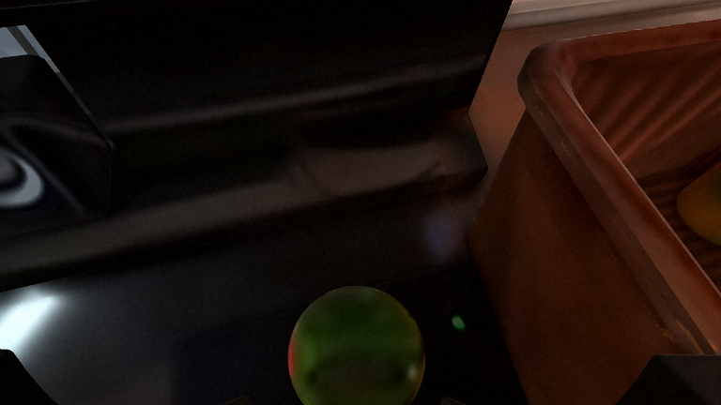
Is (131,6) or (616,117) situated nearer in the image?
(131,6)

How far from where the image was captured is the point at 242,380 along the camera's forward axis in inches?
9.62

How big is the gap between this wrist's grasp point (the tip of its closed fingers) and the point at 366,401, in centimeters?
2.2

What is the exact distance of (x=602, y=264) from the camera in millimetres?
141

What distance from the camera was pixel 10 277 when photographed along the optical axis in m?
0.254

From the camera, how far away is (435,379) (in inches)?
9.88

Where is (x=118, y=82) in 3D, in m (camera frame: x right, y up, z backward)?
(-0.150, 0.074, -0.230)

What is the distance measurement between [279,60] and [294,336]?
179 millimetres

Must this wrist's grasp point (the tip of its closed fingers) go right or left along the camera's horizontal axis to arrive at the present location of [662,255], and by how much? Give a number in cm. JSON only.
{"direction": "right", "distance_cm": 9.5}

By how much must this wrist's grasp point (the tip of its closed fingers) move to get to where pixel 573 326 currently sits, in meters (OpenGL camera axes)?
(0.103, 0.023, -0.024)

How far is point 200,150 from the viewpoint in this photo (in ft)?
0.969

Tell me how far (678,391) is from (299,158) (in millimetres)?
296

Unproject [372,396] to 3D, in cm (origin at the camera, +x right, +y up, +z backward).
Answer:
(0.5, -8.7, -16.5)

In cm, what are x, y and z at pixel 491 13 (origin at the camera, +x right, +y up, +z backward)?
(9.7, 14.0, -27.3)

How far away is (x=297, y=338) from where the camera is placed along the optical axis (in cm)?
17.7

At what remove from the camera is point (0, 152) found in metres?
0.205

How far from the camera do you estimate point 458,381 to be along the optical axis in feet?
0.824

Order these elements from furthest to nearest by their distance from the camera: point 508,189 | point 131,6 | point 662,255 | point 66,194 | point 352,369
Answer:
point 66,194
point 508,189
point 352,369
point 131,6
point 662,255

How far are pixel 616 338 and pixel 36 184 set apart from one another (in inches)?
12.58

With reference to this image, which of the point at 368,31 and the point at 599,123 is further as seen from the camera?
the point at 368,31

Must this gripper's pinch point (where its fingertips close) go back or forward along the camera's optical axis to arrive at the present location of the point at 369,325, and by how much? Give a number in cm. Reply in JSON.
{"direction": "forward", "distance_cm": 3.7}

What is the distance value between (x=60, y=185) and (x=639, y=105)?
1.182 feet

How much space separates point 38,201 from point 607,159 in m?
0.318

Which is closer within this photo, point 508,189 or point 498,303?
point 508,189

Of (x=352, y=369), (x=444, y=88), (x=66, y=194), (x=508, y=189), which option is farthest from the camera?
(x=444, y=88)

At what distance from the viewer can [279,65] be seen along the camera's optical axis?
25.4 centimetres

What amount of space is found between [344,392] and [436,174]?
0.201 m
